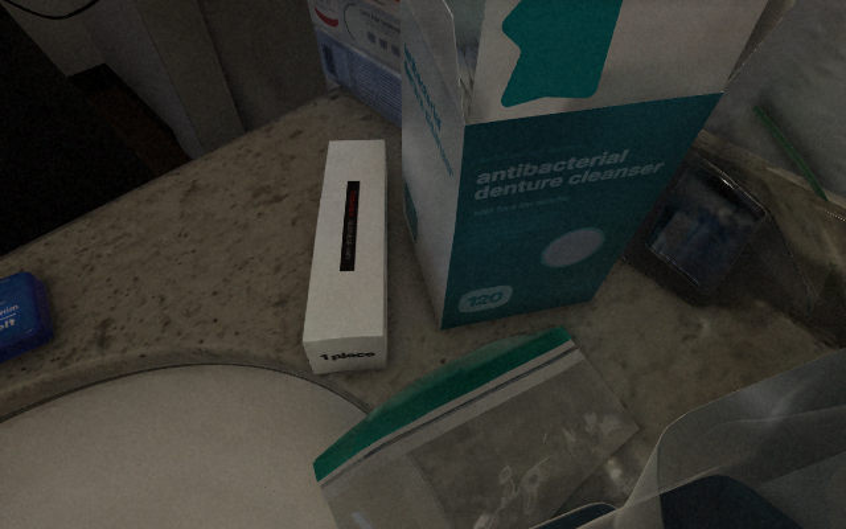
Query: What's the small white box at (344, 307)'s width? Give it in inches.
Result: 1.7 in.
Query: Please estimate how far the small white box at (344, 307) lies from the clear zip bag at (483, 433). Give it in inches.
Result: 3.9 in.
